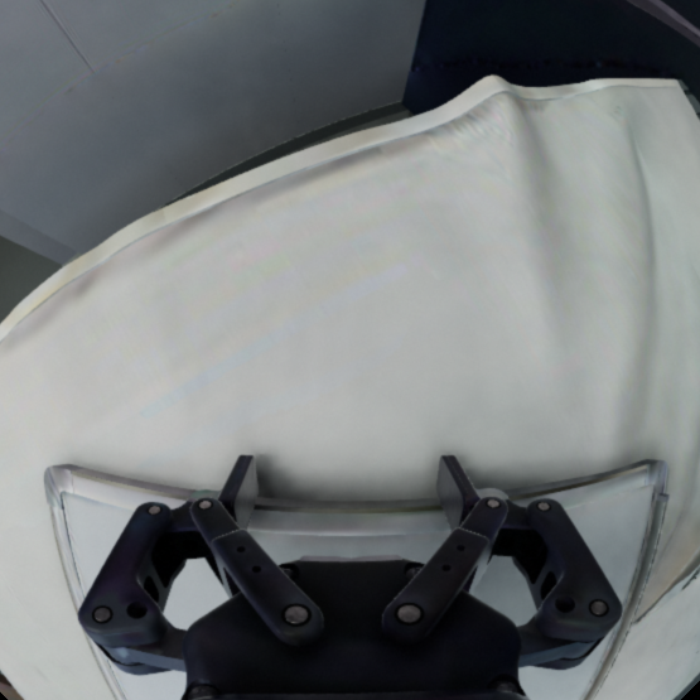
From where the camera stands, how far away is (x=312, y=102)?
792mm

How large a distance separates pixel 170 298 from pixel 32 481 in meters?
0.17

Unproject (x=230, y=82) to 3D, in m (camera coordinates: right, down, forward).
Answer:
(-0.280, -0.623, 0.593)

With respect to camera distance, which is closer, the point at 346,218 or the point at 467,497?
the point at 467,497

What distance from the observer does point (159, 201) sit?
85.5 centimetres

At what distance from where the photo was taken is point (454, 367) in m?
0.16

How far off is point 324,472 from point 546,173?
215 mm

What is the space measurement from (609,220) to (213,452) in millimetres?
277

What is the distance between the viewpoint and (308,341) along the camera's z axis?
6.44 inches

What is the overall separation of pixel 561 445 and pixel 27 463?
0.34 meters

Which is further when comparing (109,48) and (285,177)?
(109,48)

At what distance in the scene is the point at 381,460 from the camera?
0.16 meters

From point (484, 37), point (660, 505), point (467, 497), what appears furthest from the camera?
point (484, 37)

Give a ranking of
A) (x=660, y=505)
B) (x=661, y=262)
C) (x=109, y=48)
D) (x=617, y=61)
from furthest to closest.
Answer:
(x=109, y=48) → (x=617, y=61) → (x=661, y=262) → (x=660, y=505)

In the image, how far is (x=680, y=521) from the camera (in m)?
0.15

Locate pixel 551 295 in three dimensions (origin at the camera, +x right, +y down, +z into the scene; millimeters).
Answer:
(111, -29, 164)

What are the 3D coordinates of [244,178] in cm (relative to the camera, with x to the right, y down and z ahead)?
(-5.8, -9.4, 16.5)

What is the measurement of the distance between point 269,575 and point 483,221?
0.19 m

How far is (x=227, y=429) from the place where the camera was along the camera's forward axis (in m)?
0.16

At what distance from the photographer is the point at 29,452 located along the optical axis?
0.499 ft

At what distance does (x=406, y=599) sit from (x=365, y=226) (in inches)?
6.29

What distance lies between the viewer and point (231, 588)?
3.28 inches

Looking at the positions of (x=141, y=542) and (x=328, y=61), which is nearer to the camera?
(x=141, y=542)
